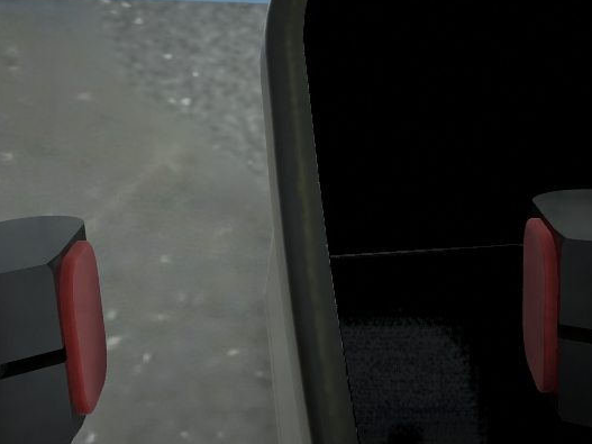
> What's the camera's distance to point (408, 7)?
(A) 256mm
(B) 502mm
(A)
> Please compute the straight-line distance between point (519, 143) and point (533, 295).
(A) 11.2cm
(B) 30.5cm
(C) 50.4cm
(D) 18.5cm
(D)
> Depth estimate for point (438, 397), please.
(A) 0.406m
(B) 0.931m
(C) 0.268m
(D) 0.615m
(A)
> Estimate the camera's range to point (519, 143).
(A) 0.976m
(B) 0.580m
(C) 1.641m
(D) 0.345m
(D)
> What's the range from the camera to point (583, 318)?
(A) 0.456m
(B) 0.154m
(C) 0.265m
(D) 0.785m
(B)
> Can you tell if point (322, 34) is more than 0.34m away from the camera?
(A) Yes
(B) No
(B)
